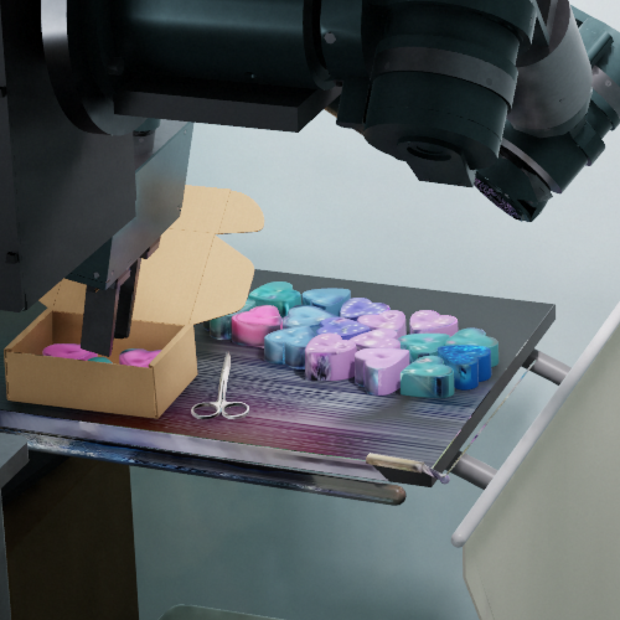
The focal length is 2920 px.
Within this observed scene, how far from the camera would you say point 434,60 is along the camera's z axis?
5.054ft

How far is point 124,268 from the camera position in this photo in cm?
216.0

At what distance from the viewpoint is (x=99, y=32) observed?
160.0cm

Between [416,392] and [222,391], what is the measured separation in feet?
0.500

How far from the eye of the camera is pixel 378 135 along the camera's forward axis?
5.145 feet

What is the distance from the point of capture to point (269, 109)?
5.253 ft

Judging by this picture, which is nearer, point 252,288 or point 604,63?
point 604,63

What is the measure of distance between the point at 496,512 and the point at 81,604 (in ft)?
2.223

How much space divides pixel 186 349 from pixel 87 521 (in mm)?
292

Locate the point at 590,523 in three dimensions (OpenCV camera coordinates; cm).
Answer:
(21.0, 16.0, 218.5)

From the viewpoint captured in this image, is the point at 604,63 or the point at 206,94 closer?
the point at 206,94

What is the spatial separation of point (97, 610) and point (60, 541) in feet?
0.382

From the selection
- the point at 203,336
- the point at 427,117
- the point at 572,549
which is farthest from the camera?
the point at 203,336

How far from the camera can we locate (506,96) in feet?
5.112

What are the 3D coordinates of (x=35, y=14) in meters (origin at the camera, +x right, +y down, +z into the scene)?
(-0.153, -0.165, 1.629)

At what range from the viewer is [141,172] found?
2.135 meters

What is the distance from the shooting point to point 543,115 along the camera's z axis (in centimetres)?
181.5
